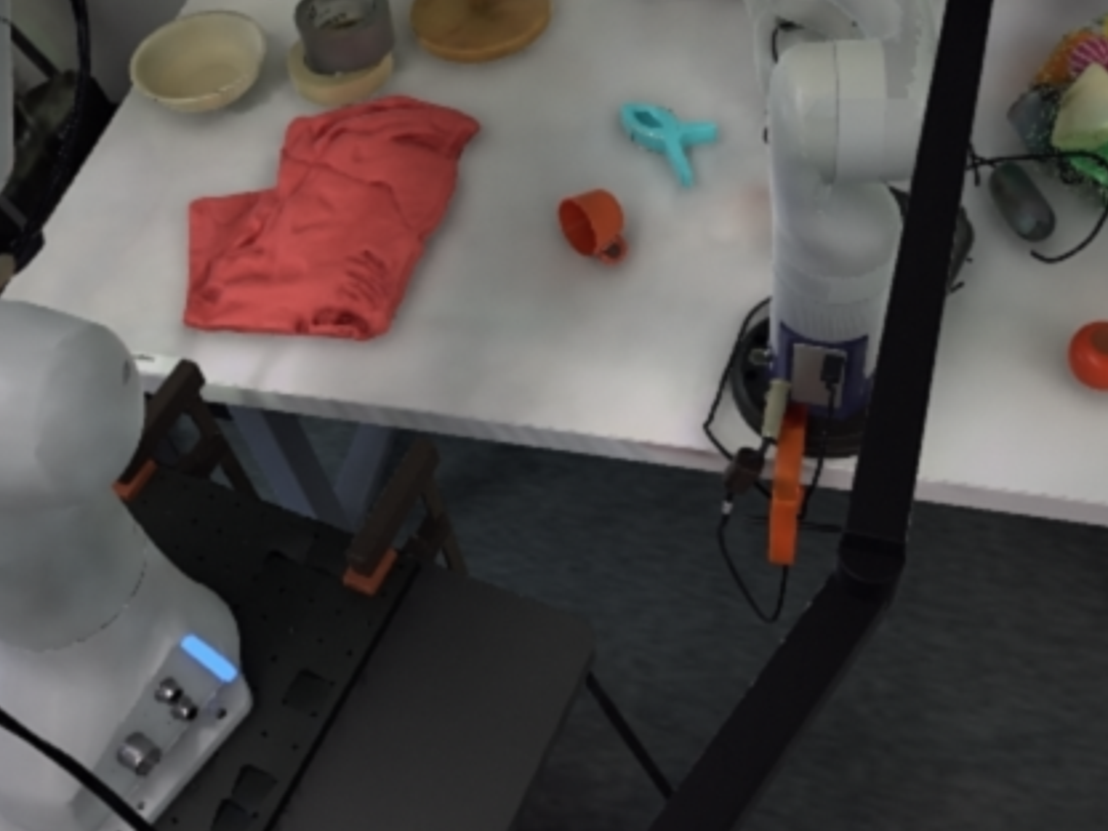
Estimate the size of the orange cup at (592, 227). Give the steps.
True size ≈ 6.2 cm
Edge pixels: (587, 191), (597, 257)
Size in pixels = √((597 - 587)² + (257 - 191)²) = 67 px
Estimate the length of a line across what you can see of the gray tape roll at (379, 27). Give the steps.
True size ≈ 10.1 cm
Edge pixels: (301, 40), (390, 10)
Size in pixels = √((390 - 301)² + (40 - 10)²) = 94 px
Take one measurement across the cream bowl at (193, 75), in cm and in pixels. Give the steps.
True size ≈ 14.2 cm
Edge pixels: (130, 61), (261, 61)
Size in pixels = 261 - 130 = 131 px
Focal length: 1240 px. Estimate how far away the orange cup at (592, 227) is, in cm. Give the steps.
Distance = focal length × true size / size in pixels = 1240 × 6.2 / 67 = 114.7 cm
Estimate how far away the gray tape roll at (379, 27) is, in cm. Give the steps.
Distance = focal length × true size / size in pixels = 1240 × 10.1 / 94 = 133.2 cm
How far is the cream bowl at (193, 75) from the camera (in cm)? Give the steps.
Distance = focal length × true size / size in pixels = 1240 × 14.2 / 131 = 134.4 cm
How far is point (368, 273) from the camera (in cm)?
116.7
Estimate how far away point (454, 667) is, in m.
0.903
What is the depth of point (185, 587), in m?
0.868
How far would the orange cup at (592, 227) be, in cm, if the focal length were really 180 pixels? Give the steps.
Distance = focal length × true size / size in pixels = 180 × 6.2 / 67 = 16.7 cm
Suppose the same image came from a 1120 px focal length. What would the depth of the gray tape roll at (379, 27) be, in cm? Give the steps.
Distance = focal length × true size / size in pixels = 1120 × 10.1 / 94 = 120.3 cm
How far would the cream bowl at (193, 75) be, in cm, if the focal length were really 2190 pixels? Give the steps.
Distance = focal length × true size / size in pixels = 2190 × 14.2 / 131 = 237.4 cm
